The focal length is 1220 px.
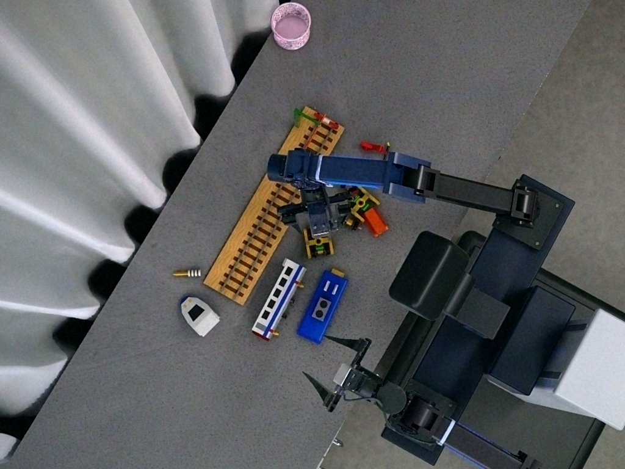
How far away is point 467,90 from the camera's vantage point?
2.877 metres

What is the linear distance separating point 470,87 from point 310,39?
396 millimetres

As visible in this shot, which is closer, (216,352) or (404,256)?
(404,256)

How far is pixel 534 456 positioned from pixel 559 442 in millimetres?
79

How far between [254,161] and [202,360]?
480 millimetres

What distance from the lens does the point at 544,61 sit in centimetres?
288.4

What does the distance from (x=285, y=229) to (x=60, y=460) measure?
74.0cm

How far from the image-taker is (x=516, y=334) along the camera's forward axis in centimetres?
260.2

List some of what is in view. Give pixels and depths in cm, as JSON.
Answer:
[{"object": "train nose", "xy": [201, 323], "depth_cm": 276.9}, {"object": "roof", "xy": [334, 292], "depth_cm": 278.5}, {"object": "orange block", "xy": [372, 220], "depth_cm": 282.2}, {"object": "pink mesh container", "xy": [296, 33], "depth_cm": 288.8}, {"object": "bogie", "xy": [322, 240], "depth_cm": 280.9}]

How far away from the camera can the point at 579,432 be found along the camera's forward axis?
131.20 inches

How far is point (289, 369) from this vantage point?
9.231ft

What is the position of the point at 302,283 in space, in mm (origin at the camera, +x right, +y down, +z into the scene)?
(-23, 114, 2833)

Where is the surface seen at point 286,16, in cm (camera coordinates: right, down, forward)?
(-6.2, -51.8, 289.2)

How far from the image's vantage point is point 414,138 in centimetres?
286.6

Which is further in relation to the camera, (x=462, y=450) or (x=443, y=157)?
(x=443, y=157)

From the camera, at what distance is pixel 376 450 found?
358.6 cm

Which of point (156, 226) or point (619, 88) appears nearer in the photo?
point (156, 226)

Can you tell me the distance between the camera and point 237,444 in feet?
9.176
